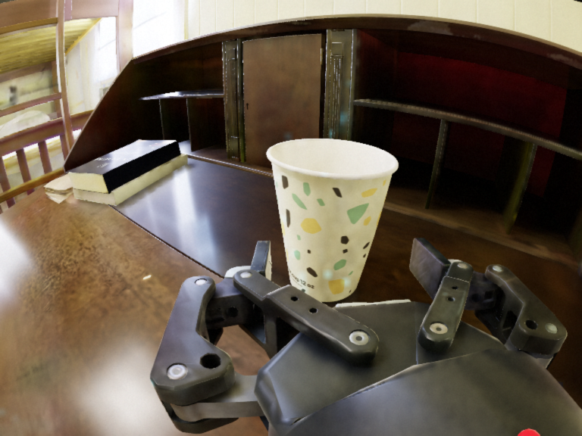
Determine the vertical component, in the gripper camera image, of the cream book located at x=183, y=160's offset from the gripper's pointing line. In cm, please. up by 1.7 cm
I'm trying to aim at the black thick book located at x=109, y=176 — tell me the sideways and up/down shift. In cm, please. left by 29.4 cm and up by 1.9 cm
How far forward, along the gripper's axis, is point x=376, y=89 from the tips of the jaws? In cm, please. approximately 29.6 cm
How far forward of the tool tip is the cream book located at x=183, y=160, along the tool axis? In cm, please. approximately 36.3 cm
